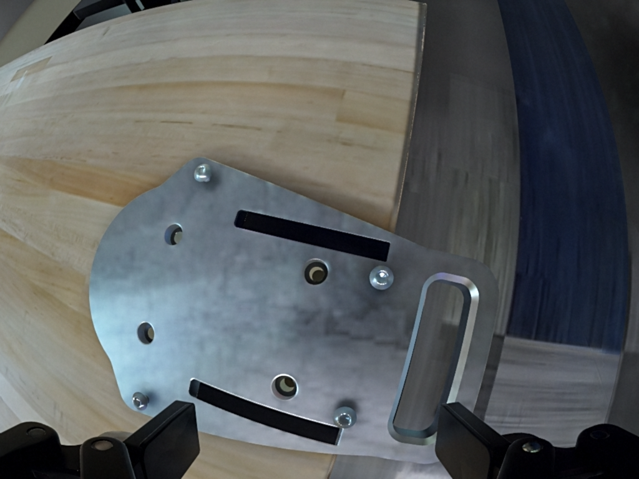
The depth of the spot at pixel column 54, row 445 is 4.1 cm.
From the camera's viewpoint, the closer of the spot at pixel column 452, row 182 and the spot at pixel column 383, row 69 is the spot at pixel column 383, row 69.
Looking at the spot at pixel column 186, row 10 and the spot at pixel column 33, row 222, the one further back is the spot at pixel column 186, row 10.
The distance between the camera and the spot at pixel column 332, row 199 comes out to 20.7 cm.
